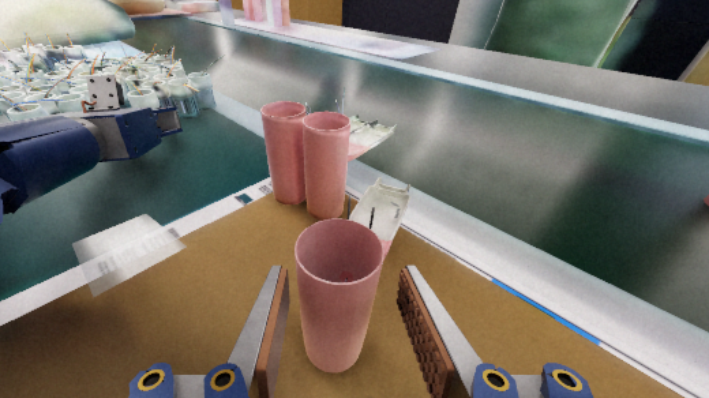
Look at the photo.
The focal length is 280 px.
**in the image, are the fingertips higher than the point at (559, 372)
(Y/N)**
Y

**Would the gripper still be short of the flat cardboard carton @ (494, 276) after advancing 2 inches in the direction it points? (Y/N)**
Y

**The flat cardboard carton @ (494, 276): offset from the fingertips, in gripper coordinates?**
Right: 12.9 centimeters; down: 5.0 centimeters; forward: 7.6 centimeters

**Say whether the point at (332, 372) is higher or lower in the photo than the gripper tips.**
Lower

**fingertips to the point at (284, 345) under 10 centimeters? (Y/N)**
Y

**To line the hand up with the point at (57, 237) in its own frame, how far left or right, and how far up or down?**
Left: 25.1 centimeters; down: 3.4 centimeters

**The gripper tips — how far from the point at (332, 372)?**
7.1 centimeters

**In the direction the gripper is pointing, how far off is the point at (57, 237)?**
11.3 centimeters

